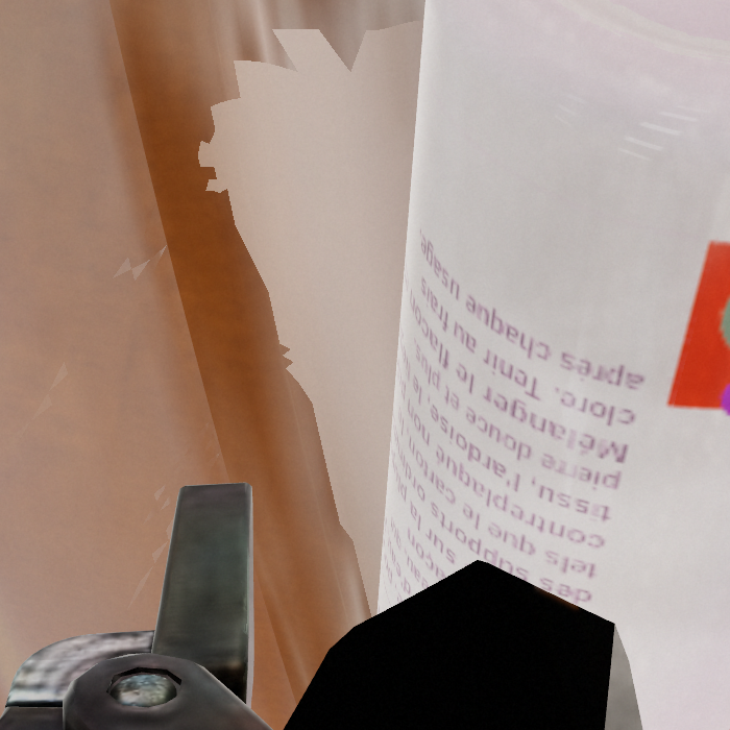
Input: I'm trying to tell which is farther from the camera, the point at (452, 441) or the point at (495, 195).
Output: The point at (452, 441)
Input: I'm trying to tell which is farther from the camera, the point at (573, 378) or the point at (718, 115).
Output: The point at (573, 378)
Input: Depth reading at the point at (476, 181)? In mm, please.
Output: 133 millimetres
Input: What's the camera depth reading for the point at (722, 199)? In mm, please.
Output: 121 millimetres
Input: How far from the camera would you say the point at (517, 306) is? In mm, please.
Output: 136 millimetres
